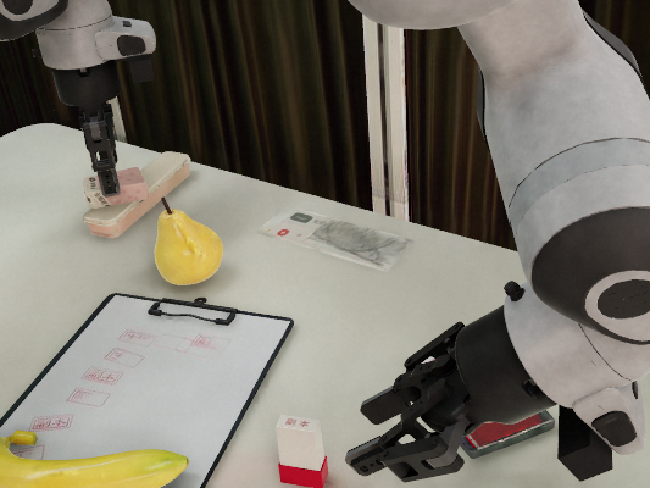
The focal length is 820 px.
Looking at this photo, what's the depth of point column 334, row 137?
(A) 101.9 inches
(B) 22.1 inches
(C) 47.5 inches
(D) 10.3 inches
(C) 47.5 inches
Which is the closer of the two, the yellow pear seen at column 200, row 251 or point column 327, row 145?
(A) the yellow pear seen at column 200, row 251
(B) point column 327, row 145
(A) the yellow pear seen at column 200, row 251
What's the camera depth reading for the long case seen at column 164, row 192?
(A) 135.4 inches
(B) 77.0 inches
(C) 43.8 inches
(C) 43.8 inches
